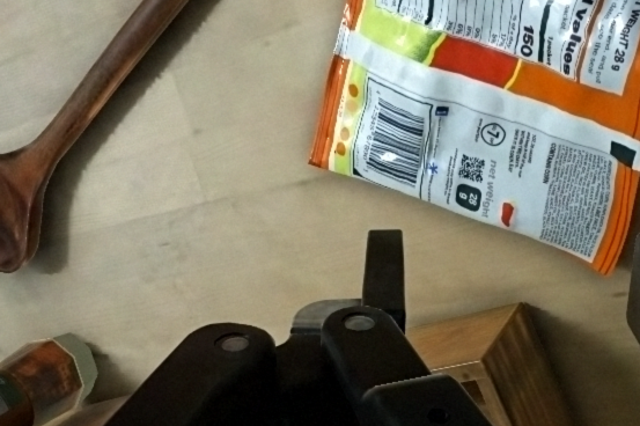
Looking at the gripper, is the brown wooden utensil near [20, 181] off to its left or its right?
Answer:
It's left for the brown wooden utensil near [20, 181].
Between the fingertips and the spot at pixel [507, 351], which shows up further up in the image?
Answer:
In the image, the fingertips appear further up.
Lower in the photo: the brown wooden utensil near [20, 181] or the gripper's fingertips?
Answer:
The gripper's fingertips are lower in the photo.
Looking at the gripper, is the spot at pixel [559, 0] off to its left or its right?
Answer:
It's right for the spot at pixel [559, 0].
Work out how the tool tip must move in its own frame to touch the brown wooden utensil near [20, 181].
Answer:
It's 0.229 metres to the left, 0.074 metres down and 0.260 metres forward in the gripper's frame.
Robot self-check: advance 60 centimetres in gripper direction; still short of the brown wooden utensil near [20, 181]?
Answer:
no
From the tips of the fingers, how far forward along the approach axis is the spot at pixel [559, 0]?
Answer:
0.109 metres in the pointing direction.
